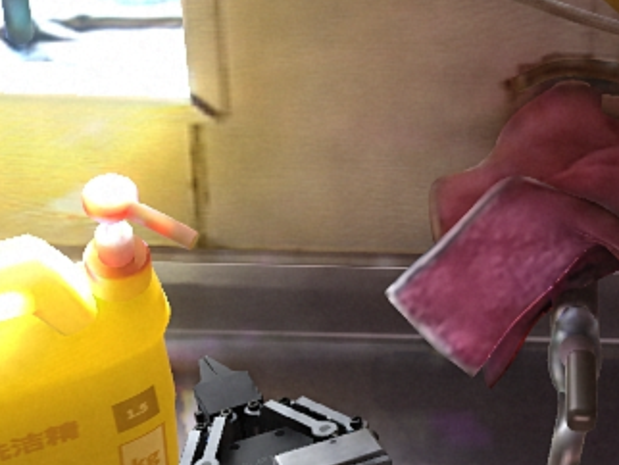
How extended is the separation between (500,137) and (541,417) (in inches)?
7.36

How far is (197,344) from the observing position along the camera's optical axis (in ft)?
5.643

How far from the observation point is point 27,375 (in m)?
1.500

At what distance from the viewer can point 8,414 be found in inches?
59.20

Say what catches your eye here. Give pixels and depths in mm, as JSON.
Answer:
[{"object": "silver tap", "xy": [568, 452], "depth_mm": 1470}, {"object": "pink cloth", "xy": [556, 206], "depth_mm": 1476}]

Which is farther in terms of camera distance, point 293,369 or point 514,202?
point 293,369

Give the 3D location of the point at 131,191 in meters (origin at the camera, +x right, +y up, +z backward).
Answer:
(-0.084, 0.020, -1.456)

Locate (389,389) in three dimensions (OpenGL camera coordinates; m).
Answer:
(0.044, -0.086, -1.699)

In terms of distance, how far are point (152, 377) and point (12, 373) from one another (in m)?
0.074

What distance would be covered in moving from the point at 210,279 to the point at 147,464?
0.145 metres

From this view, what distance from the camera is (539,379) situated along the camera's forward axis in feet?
5.580

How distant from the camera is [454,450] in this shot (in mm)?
1672

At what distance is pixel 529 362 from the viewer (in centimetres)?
170.8

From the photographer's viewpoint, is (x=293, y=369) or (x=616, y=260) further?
(x=293, y=369)

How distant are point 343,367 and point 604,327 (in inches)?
5.76

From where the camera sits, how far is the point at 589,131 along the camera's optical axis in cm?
152.4

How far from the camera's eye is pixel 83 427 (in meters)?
1.533
